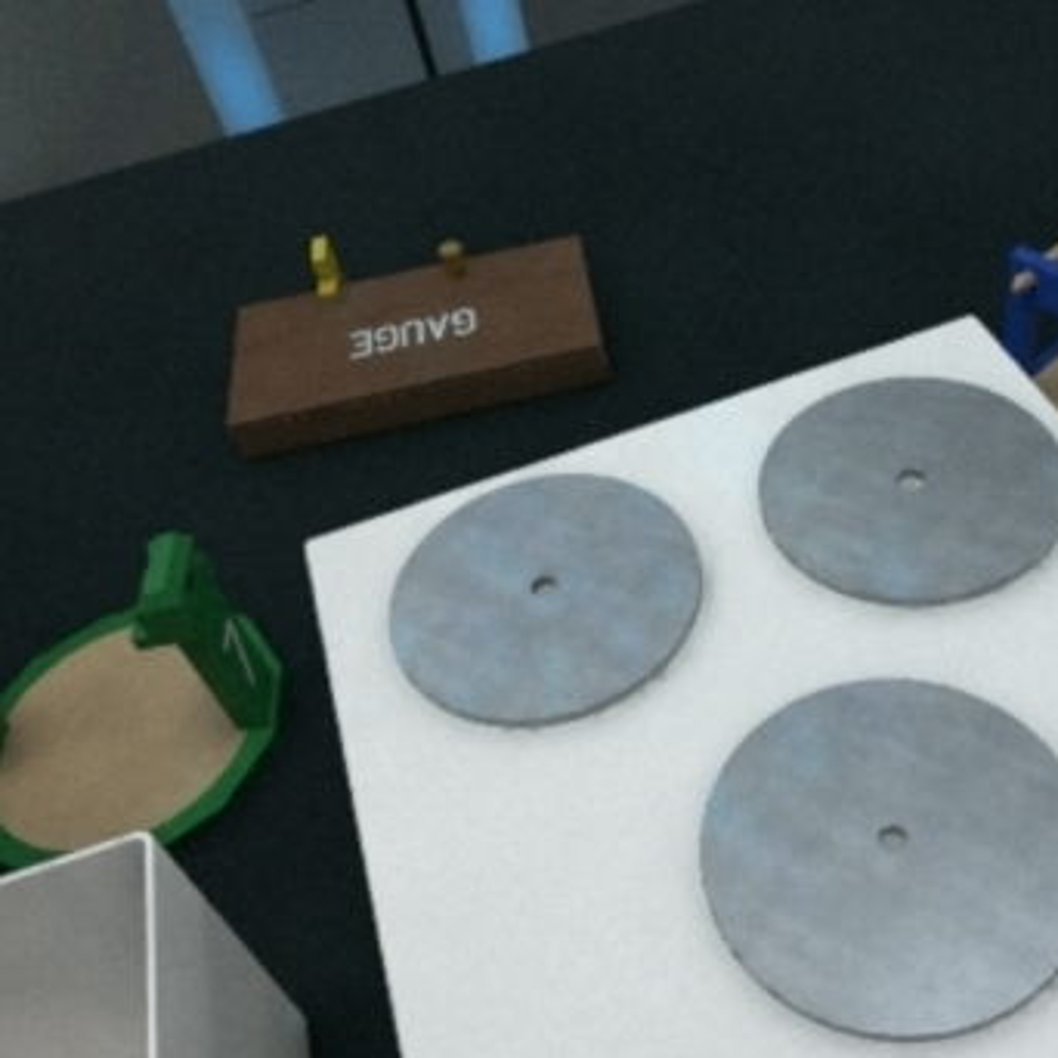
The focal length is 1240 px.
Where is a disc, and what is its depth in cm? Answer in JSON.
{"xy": [858, 957], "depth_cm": 32.9}
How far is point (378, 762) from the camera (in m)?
0.40
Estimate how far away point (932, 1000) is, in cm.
31.9
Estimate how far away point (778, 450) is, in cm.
46.1
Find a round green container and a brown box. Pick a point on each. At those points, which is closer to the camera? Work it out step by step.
Round green container: at (187, 725), depth ≈ 58.9 cm
Brown box: at (502, 344), depth ≈ 71.7 cm
Depths: 58.9 < 71.7
Answer: round green container
